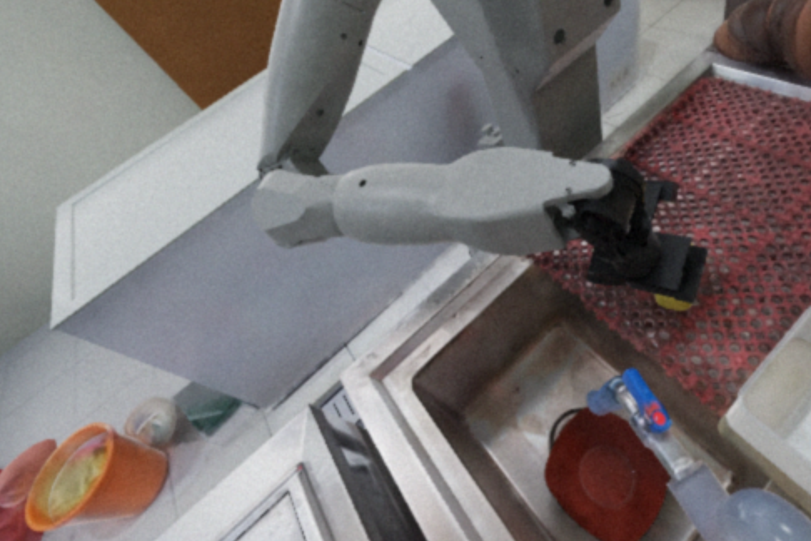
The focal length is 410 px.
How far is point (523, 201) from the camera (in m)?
0.382
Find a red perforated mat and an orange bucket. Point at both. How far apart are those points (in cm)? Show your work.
Red perforated mat: pixel (720, 97), depth ≈ 81.4 cm
Orange bucket: pixel (89, 458), depth ≈ 144.2 cm
Gap across the image ≈ 214.4 cm
Depth gap = 144.2 - 81.4 = 62.8 cm
Straight-line distance = √(gap across the image² + depth gap²) = √(214.4² + 62.8²) = 223.4 cm
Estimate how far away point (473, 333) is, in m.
0.710
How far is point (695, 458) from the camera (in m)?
0.691
